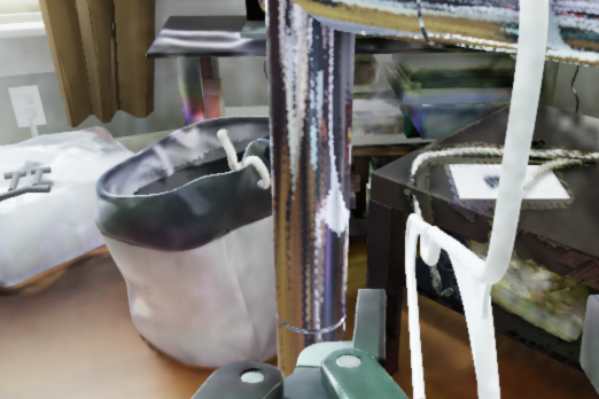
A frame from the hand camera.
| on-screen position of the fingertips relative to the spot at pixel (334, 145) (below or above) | below |
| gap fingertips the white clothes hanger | 21 mm |
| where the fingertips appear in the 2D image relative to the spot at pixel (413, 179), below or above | below |
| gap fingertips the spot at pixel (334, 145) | 69 mm |
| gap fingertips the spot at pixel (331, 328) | 70 mm |
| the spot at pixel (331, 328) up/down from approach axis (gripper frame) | 26 mm down |
